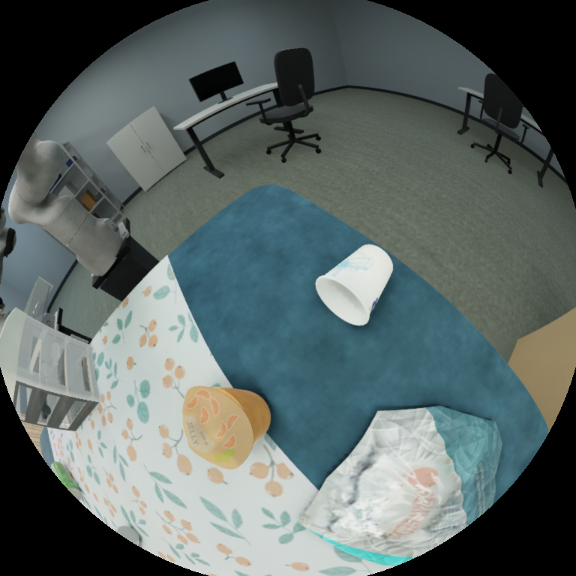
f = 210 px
Which lies at a shorter distance from the camera: the snack bag near (385, 479) or the point at (424, 375)? -> the snack bag near (385, 479)
Distance from the white paper cup near (363, 286) to the snack bag near (385, 479)? No need to be exact. -> 19 centimeters
Depth of the white paper cup near (363, 286) from the viewer? No need to be exact. -> 17 centimeters
Could you estimate how far the white organizer near (73, 364) is from the camera? No need to be exact. -> 23 centimeters
I need to know: is the point at (388, 325) nearer the camera than the orange jelly cup near (220, 427) is? -> no
Looking at this photo, what's the depth of the point at (403, 394)? No need to be exact. -> 17 centimeters
How far into the scene is the point at (255, 321), counting from the camera? No need to be exact. -> 25 centimeters
